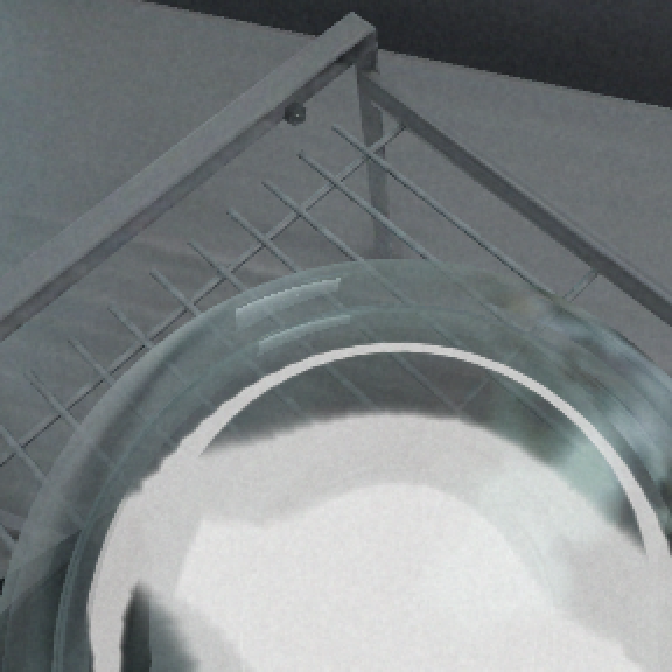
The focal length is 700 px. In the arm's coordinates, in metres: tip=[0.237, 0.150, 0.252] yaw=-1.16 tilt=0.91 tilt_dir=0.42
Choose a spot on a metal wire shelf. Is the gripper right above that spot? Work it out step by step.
Metal wire shelf: at (199, 150)
Where the gripper would land: (419, 616)
Offset right in the image: about -0.069 m
Offset up in the image: about 0.137 m
Image right, in the arm's axes = (cos(yaw), sin(yaw)) = (cos(-1.16), sin(-1.16)) = (0.399, -0.917)
Image up, in the arm's axes = (-sin(yaw), cos(yaw)) = (0.917, 0.399)
Move = offset right * image right + offset up * image up = -0.069 * (0.399, -0.917) + 0.137 * (0.917, 0.399) = (0.098, 0.118) m
New position = tip + move = (0.237, 0.150) + (0.098, 0.118) = (0.335, 0.268) m
Distance to move = sqrt(0.098^2 + 0.118^2) = 0.153 m
Lined up (within 0.02 m)? 0.153 >= 0.02, so no
